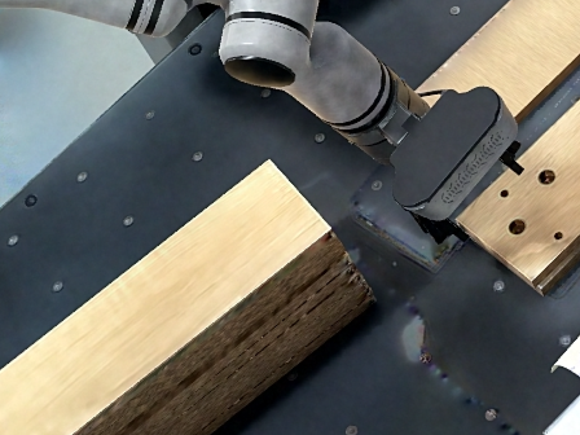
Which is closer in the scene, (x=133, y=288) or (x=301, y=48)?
(x=301, y=48)

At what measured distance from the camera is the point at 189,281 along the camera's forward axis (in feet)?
5.07

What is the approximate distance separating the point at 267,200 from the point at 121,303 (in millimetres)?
139

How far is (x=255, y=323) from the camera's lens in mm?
1564

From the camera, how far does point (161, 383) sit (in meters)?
1.53

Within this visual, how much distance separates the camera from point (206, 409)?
1.59 meters

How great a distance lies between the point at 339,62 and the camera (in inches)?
52.05

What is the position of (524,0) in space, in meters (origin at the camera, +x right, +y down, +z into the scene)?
(0.203, -0.187, 1.719)

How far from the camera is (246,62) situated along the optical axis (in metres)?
1.27

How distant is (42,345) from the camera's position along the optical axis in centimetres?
156.1

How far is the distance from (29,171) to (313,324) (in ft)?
4.24

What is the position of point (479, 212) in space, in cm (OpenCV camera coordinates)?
(15.3, -0.4, 161.1)

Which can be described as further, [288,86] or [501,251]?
[501,251]

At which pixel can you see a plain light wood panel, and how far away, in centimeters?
(26, 421), 153.0 centimeters

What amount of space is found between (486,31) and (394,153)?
15.25 inches

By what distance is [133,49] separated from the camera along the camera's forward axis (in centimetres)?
287.7

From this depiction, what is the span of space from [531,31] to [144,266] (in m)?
0.40
